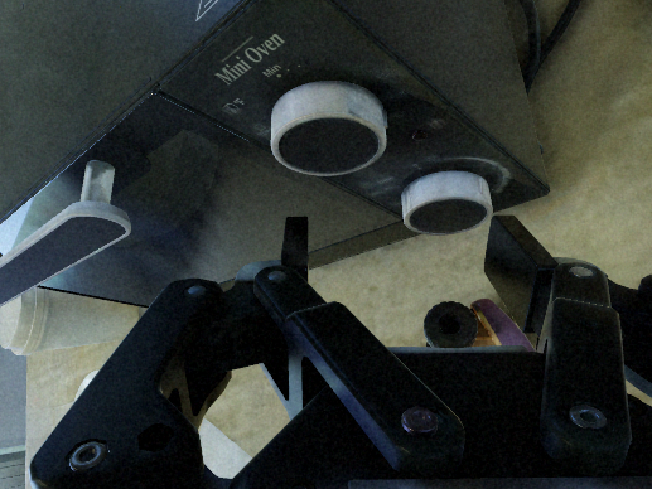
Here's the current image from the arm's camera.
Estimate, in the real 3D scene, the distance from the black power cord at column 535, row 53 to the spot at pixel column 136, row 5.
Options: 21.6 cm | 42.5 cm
21.6 cm
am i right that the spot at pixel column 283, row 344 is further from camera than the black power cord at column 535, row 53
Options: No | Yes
No
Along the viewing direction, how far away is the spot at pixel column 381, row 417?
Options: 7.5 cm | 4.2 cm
7.5 cm
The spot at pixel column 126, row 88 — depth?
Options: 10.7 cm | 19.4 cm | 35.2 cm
19.4 cm
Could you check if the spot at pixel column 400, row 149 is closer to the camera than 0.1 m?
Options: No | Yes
No
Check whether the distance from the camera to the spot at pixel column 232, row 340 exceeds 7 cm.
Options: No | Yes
Yes
